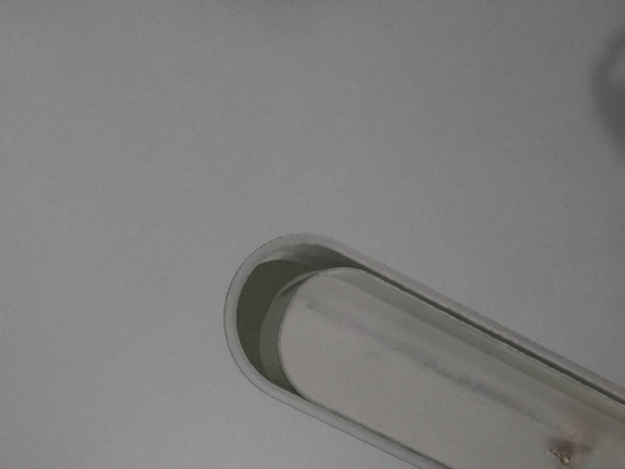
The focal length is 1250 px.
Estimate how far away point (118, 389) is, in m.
0.46
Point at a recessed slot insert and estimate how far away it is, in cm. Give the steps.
Pixel: (320, 330)
Edges: (388, 453), (463, 304)
Size in pixels = √((463 − 388)² + (453 − 304)²) = 167 px
Actual size ≈ 6.6 cm
Depth = focal length × actual size / size in pixels = 1250 × 6.6 / 167 = 49.4 cm
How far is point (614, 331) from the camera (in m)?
0.51
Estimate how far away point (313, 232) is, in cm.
48.6
